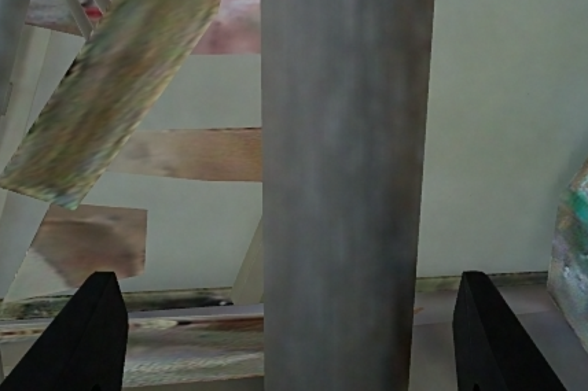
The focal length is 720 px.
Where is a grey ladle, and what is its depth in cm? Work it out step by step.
Location: (346, 342)
Edges: (261, 94), (428, 94)
Size in pixels = 428 - 261 = 167 px
Physical size ≈ 1.8 cm
Distance = focal length · physical size / size in pixels = 720 · 1.8 / 167 = 7.8 cm
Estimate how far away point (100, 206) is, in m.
0.39
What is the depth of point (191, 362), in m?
0.34
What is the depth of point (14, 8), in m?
0.31
